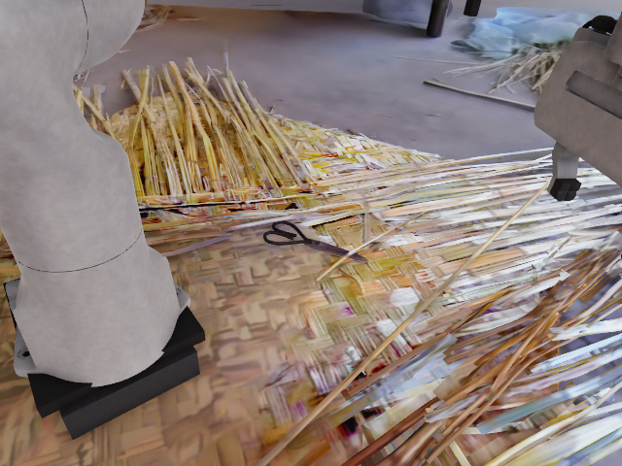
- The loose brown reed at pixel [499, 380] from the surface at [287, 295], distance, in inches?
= 11.7
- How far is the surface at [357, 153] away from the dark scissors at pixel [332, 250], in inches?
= 14.7
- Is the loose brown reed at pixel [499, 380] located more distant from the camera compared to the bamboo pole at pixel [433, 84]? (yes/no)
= No
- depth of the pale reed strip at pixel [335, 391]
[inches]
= 19.6
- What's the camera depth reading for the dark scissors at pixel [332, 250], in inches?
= 28.4
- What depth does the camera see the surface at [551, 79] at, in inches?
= 14.0
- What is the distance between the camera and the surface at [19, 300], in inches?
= 15.7
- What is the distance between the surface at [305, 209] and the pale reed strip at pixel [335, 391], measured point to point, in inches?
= 16.0
